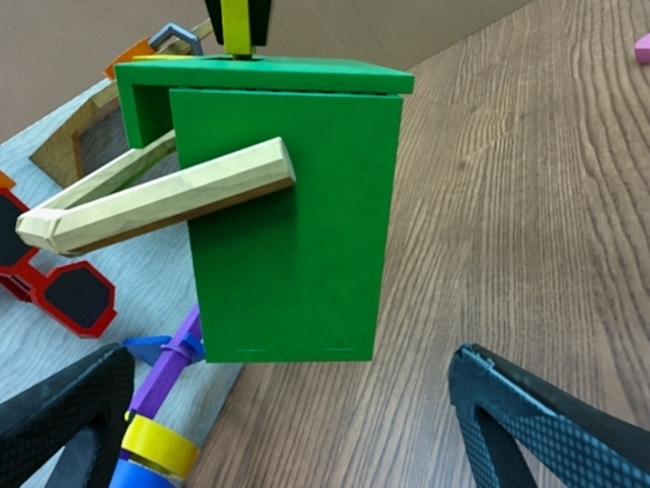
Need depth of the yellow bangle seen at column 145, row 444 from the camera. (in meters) about 0.226 meters
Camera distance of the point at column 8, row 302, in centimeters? about 27.0 centimeters
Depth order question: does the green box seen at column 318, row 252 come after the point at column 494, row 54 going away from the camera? no
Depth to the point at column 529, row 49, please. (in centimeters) about 57.4 centimeters
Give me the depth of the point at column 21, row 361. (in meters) about 0.270 meters
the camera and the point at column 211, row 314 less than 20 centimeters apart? yes
